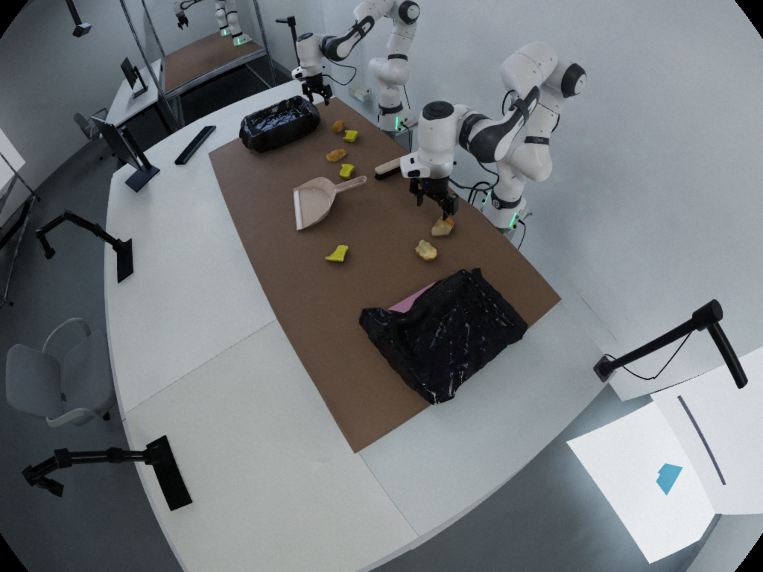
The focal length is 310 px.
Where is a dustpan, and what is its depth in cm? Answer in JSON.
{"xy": [319, 202], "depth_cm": 116.0}
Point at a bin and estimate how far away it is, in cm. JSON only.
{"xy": [433, 328], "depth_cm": 83.3}
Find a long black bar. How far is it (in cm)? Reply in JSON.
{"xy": [201, 136], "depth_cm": 147.4}
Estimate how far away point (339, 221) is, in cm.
111.1
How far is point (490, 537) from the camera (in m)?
1.13
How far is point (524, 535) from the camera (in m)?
1.11
